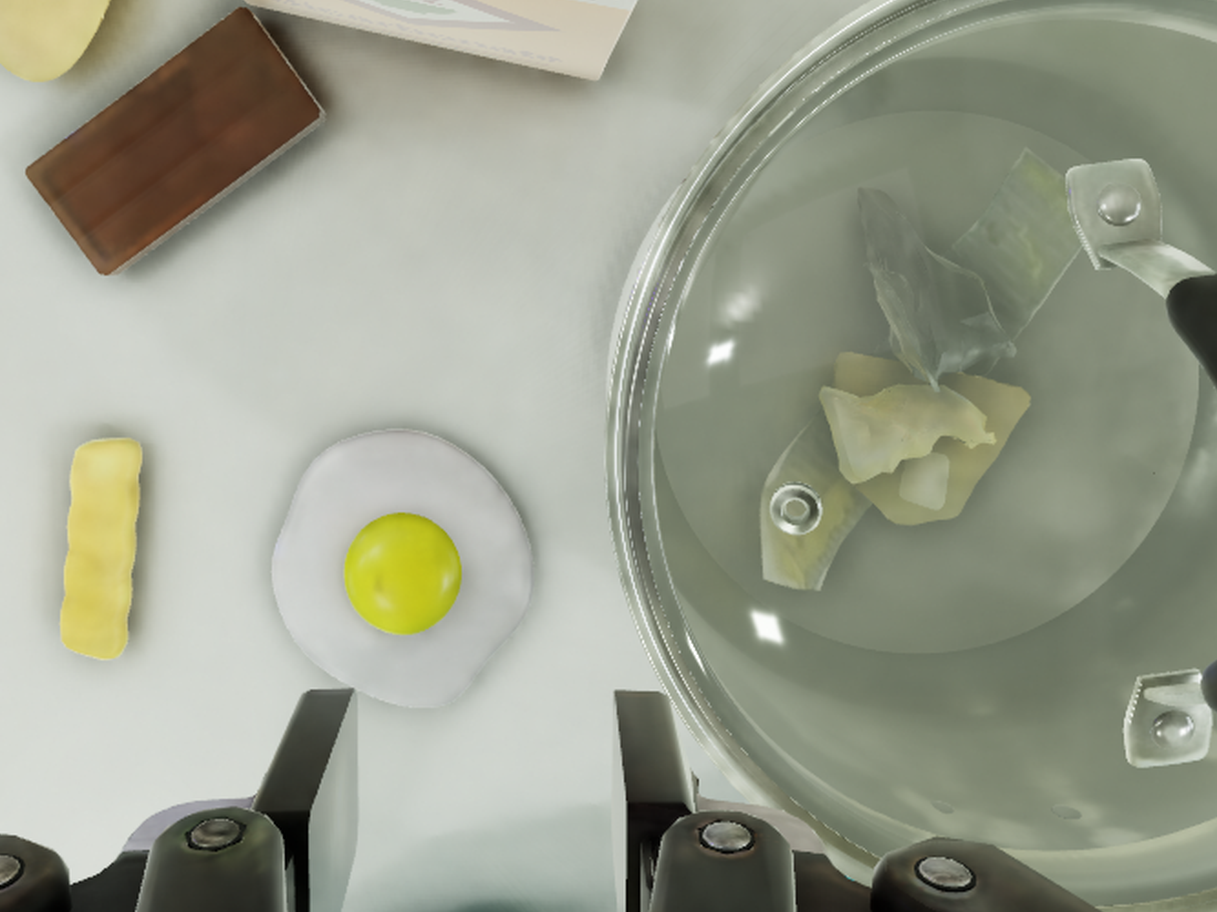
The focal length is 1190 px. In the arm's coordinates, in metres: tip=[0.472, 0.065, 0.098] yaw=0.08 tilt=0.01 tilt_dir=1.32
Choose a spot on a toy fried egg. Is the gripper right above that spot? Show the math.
Toy fried egg: at (400, 602)
Going straight down, the gripper lands at: (500, 509)
Gap right in the picture ≈ -0.025 m
Gap up in the picture ≈ -0.022 m
Picture right, in the arm's axes = (cos(yaw), sin(yaw)) = (cos(0.08), sin(0.08)) = (0.997, 0.080)
Picture up, in the arm's axes = (-sin(yaw), cos(yaw)) = (-0.080, 0.997)
Move = gap right * picture right + gap up * picture up = -0.025 * (0.997, 0.080) + (-0.022) * (-0.080, 0.997) = (-0.023, -0.024) m
New position = tip + move = (0.472, 0.065) + (-0.023, -0.024) = (0.449, 0.041) m
Distance to move = sqrt((-0.023)^2 + (-0.024)^2) = 0.033 m
Lined up (within 0.02 m)? 0.033 >= 0.02, so no
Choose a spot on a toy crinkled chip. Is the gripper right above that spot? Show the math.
Toy crinkled chip: at (88, 610)
Going straight down, the gripper lands at: (500, 509)
Gap right in the picture ≈ -0.103 m
Gap up in the picture ≈ -0.024 m
Picture right, in the arm's axes = (cos(yaw), sin(yaw)) = (cos(0.08), sin(0.08)) = (0.997, 0.080)
Picture up, in the arm's axes = (-sin(yaw), cos(yaw)) = (-0.080, 0.997)
Move = gap right * picture right + gap up * picture up = -0.103 * (0.997, 0.080) + (-0.024) * (-0.080, 0.997) = (-0.101, -0.032) m
New position = tip + move = (0.472, 0.065) + (-0.101, -0.032) = (0.371, 0.033) m
Distance to move = sqrt((-0.101)^2 + (-0.032)^2) = 0.106 m
Lined up (within 0.02 m)? 0.106 >= 0.02, so no
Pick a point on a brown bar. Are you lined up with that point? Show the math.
Brown bar: at (170, 179)
Going straight down, the gripper lands at: (500, 509)
Gap right in the picture ≈ -0.080 m
Gap up in the picture ≈ 0.084 m
Picture right, in the arm's axes = (cos(yaw), sin(yaw)) = (cos(0.08), sin(0.08)) = (0.997, 0.080)
Picture up, in the arm's axes = (-sin(yaw), cos(yaw)) = (-0.080, 0.997)
Move = gap right * picture right + gap up * picture up = -0.080 * (0.997, 0.080) + 0.084 * (-0.080, 0.997) = (-0.086, 0.077) m
New position = tip + move = (0.472, 0.065) + (-0.086, 0.077) = (0.386, 0.142) m
Distance to move = sqrt((-0.086)^2 + 0.077^2) = 0.115 m
Lined up (within 0.02 m)? 0.115 >= 0.02, so no
